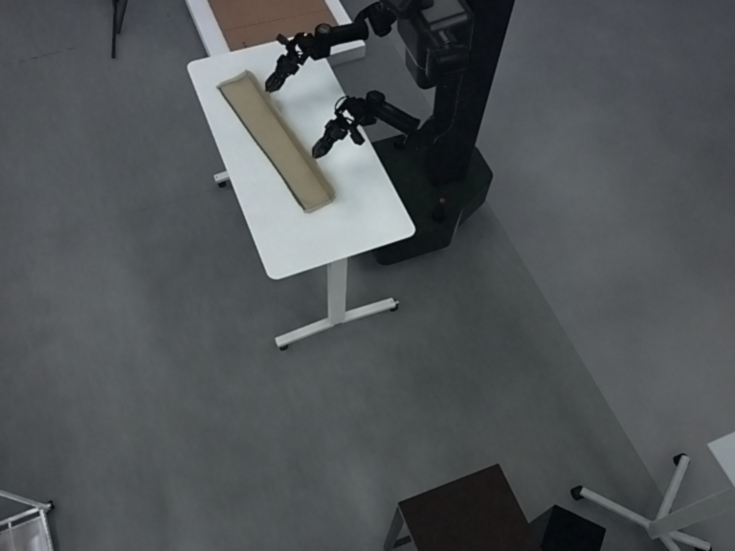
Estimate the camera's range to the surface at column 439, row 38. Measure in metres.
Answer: Around 2.39m
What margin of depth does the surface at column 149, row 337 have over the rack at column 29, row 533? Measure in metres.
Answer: Around 0.52m
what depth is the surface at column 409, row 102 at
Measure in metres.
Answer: Around 4.05m
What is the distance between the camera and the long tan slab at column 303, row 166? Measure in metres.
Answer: Around 2.79m
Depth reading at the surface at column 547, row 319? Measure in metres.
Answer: Around 3.38m
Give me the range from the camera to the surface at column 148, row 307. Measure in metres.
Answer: Around 3.33m
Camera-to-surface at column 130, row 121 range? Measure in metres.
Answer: Around 3.90m
